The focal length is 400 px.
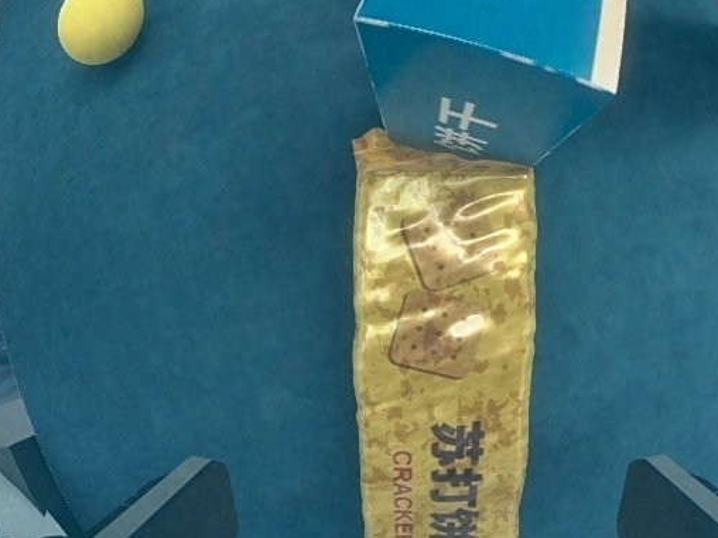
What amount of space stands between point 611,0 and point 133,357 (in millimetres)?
222

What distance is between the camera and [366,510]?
12.1 centimetres

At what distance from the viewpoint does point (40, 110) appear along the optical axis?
0.187 metres

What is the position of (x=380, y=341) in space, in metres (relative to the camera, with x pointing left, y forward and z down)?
(-0.006, 0.117, 0.021)

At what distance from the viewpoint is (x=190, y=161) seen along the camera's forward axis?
167 mm

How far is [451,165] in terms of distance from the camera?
115 mm

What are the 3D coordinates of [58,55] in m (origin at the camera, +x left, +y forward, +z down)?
(0.204, 0.186, -0.134)

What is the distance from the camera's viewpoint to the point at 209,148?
0.542 ft

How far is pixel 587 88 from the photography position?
0.057 m

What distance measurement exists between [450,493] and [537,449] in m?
0.055

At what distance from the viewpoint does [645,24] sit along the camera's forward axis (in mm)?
131

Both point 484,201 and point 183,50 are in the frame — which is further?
point 183,50

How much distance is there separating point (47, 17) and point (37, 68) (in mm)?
46

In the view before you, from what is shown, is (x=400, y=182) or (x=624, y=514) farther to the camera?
(x=400, y=182)

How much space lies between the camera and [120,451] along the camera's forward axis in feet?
0.587

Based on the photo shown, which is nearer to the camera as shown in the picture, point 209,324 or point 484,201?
point 484,201

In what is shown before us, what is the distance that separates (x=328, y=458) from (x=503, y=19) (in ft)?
0.545
